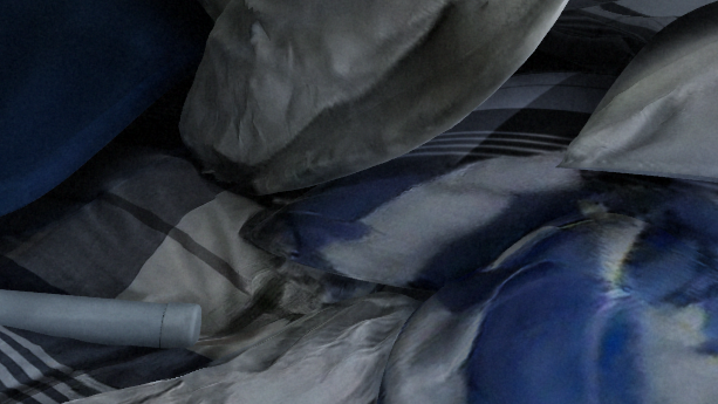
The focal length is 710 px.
Along the viewing direction, how far away is the plain pillow at (307,27), in centimetres?

45.9

Is the spot at (332,118) or is the spot at (676,31) the farther one from the camera?

spot at (676,31)

The spot at (396,305) or the spot at (418,168): which one is nearer the camera?

spot at (396,305)

Depth estimate for the spot at (306,323), please. Report lengths in centimetres.

44.1

Depth of the spot at (597,239) from the viewer, in centimetres?

43.6

